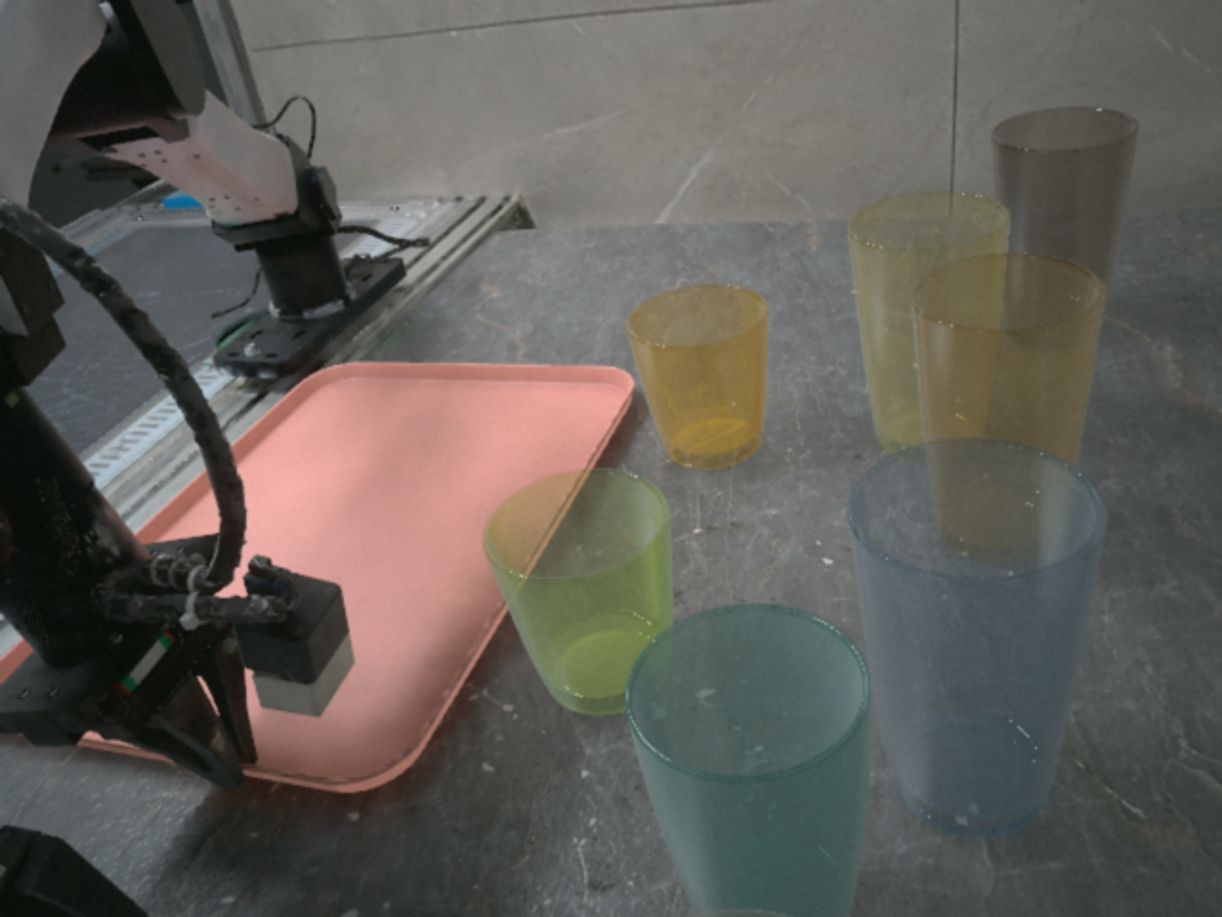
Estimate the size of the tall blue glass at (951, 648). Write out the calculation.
Real size ≈ 15.1 cm
Edge pixels: (920, 820), (990, 439)
Size in pixels = √((990 − 920)² + (820 − 439)²) = 387 px
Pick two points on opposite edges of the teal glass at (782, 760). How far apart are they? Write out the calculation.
Real size ≈ 7.3 cm
Edge pixels: (639, 760), (870, 760)
Size in pixels = 870 − 639 = 231 px
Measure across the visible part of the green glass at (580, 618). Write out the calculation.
Real size ≈ 11.5 cm
Edge pixels: (574, 470), (584, 714)
Size in pixels = √((584 − 574)² + (714 − 470)²) = 244 px
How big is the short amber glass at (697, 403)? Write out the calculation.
Real size ≈ 11.6 cm
Edge pixels: (697, 285), (697, 469)
Size in pixels = 469 − 285 = 184 px
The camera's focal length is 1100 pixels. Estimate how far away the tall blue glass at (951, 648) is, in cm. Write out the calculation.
Depth = focal length × real size / size in pixels = 1100 × 15.1 / 387 = 42.9 cm
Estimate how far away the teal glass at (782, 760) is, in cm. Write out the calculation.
Depth = focal length × real size / size in pixels = 1100 × 7.3 / 231 = 34.8 cm
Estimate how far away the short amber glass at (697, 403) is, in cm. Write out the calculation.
Depth = focal length × real size / size in pixels = 1100 × 11.6 / 184 = 69.3 cm
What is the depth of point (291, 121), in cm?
121.1
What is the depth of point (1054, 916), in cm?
39.6
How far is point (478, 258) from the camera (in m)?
1.043
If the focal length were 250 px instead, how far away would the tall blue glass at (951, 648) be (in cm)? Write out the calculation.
Depth = focal length × real size / size in pixels = 250 × 15.1 / 387 = 9.8 cm
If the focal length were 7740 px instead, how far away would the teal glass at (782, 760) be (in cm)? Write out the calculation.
Depth = focal length × real size / size in pixels = 7740 × 7.3 / 231 = 244.6 cm
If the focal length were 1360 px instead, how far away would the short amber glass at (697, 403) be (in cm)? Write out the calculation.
Depth = focal length × real size / size in pixels = 1360 × 11.6 / 184 = 85.7 cm
